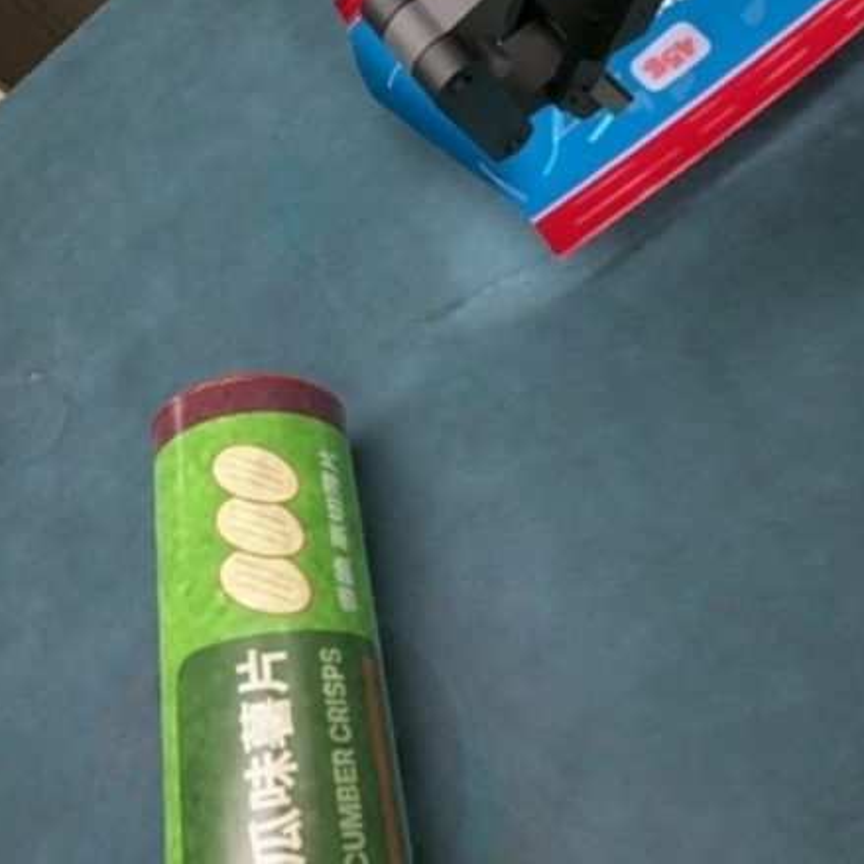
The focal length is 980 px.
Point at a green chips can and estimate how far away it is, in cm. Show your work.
Location: (258, 493)
Edges: (159, 624), (375, 617)
Size in the image = √((375 - 159)² + (624 - 617)²) = 216 px
Actual size ≈ 6.2 cm
Distance = focal length · actual size / size in the image = 980 · 6.2 / 216 = 28.1 cm
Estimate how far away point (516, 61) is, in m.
0.225
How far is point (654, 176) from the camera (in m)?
0.311
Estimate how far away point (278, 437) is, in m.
0.298
